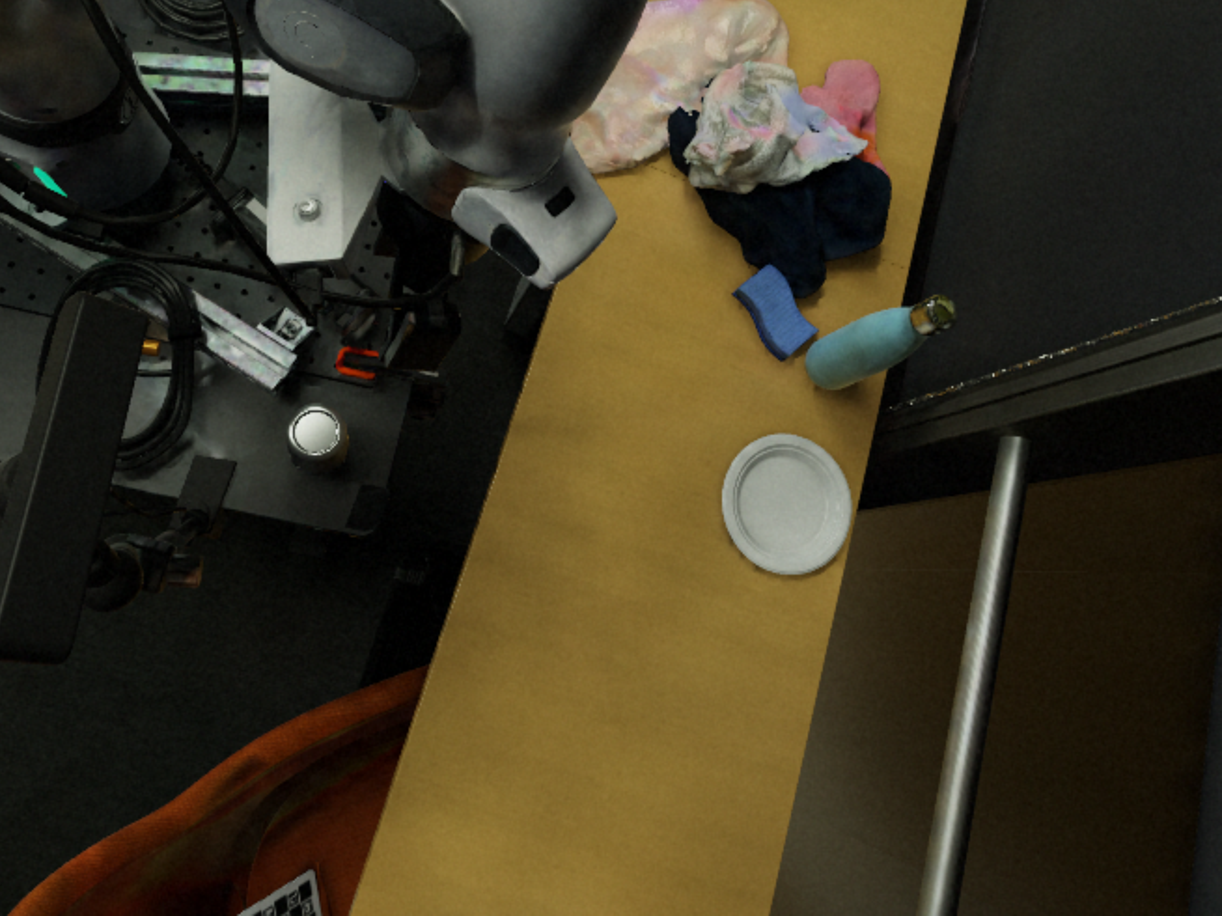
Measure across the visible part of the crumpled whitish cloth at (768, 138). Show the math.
Actual size ≈ 16.4 cm
Opposite edges: (737, 63), (788, 184)
Size in pixels = √((788 − 737)² + (184 − 63)²) = 131 px
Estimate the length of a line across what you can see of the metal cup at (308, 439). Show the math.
Actual size ≈ 5.4 cm
Opposite edges: (285, 439), (348, 439)
Size in pixels = 348 − 285 = 63 px
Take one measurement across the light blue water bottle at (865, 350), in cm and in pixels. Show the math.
Actual size ≈ 6.6 cm
Opposite edges: (851, 322), (876, 372)
Size in pixels = √((876 − 851)² + (372 − 322)²) = 56 px
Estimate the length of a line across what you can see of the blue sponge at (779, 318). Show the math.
Actual size ≈ 10.9 cm
Opposite edges: (751, 276), (798, 347)
Size in pixels = √((798 − 751)² + (347 − 276)²) = 85 px
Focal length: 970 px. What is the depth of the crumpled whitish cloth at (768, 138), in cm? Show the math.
Distance from the camera = focal length × actual size / size in pixels = 970 × 16.4 / 131 = 121.4 cm
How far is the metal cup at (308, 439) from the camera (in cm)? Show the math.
Distance from the camera = focal length × actual size / size in pixels = 970 × 5.4 / 63 = 83.1 cm
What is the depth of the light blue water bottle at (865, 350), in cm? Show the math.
Distance from the camera = focal length × actual size / size in pixels = 970 × 6.6 / 56 = 114.3 cm
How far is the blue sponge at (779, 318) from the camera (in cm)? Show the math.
Distance from the camera = focal length × actual size / size in pixels = 970 × 10.9 / 85 = 124.4 cm
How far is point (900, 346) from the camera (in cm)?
107.9
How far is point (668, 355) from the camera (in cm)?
122.1
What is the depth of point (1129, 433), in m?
1.016
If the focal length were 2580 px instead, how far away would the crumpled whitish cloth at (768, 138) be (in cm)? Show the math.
Distance from the camera = focal length × actual size / size in pixels = 2580 × 16.4 / 131 = 323.0 cm
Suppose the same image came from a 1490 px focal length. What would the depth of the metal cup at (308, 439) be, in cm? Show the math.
Distance from the camera = focal length × actual size / size in pixels = 1490 × 5.4 / 63 = 127.7 cm
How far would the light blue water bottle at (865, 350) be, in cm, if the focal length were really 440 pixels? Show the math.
Distance from the camera = focal length × actual size / size in pixels = 440 × 6.6 / 56 = 51.9 cm
